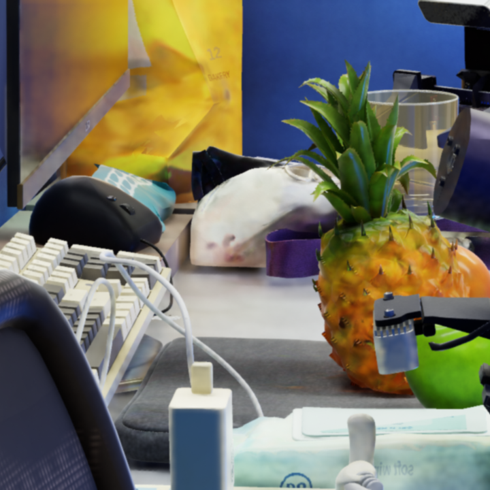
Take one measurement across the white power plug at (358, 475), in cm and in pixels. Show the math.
Physical size ≈ 2.1 cm
Edges: (337, 475), (376, 475)
Size in pixels = 376 - 337 = 39 px
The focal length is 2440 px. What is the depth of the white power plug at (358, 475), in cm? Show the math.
Distance from the camera = focal length · physical size / size in pixels = 2440 · 2.1 / 39 = 131.4 cm
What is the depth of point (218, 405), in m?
1.298
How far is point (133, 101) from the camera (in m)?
2.335
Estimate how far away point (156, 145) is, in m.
2.292
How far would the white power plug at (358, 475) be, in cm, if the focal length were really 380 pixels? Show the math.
Distance from the camera = focal length · physical size / size in pixels = 380 · 2.1 / 39 = 20.5 cm
